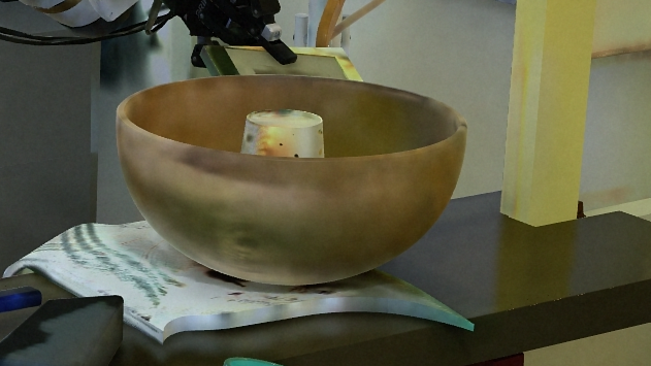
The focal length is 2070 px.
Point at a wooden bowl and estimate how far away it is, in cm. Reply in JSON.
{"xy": [249, 200], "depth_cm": 151.6}
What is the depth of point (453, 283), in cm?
167.2
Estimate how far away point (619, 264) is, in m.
1.727
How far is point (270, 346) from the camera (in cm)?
152.3
